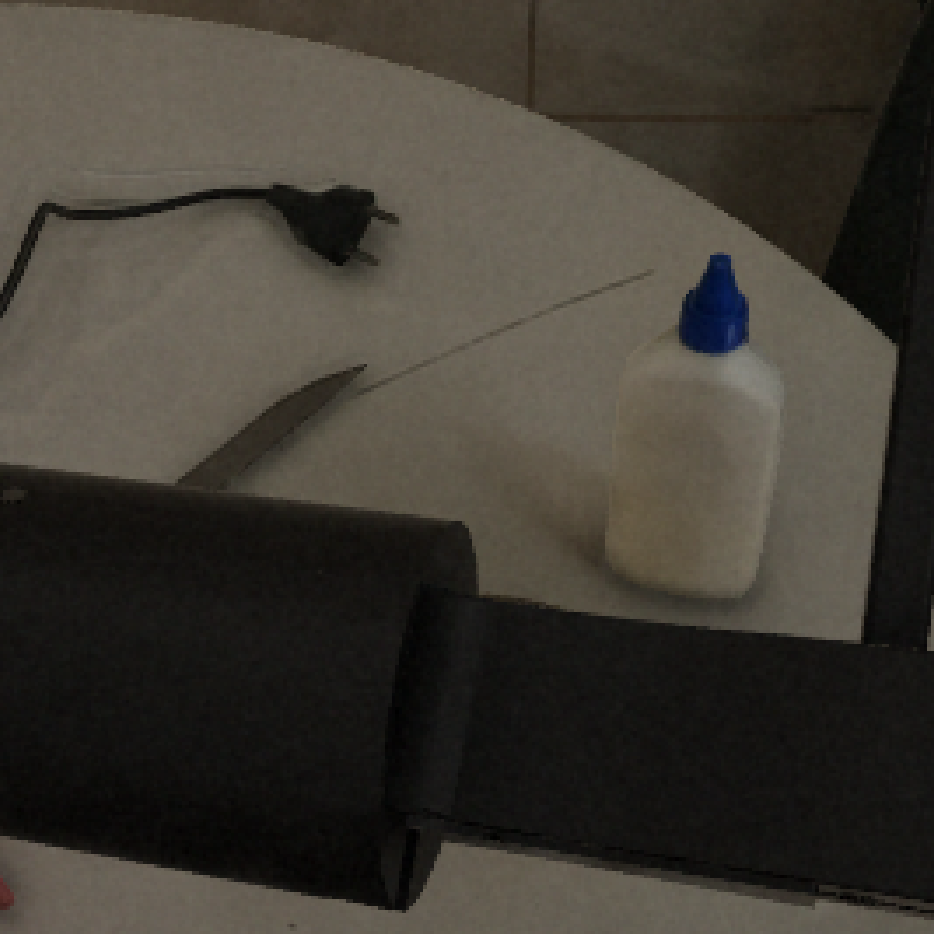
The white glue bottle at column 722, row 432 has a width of 5.3 cm.
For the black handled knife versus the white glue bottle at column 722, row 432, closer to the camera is the white glue bottle.
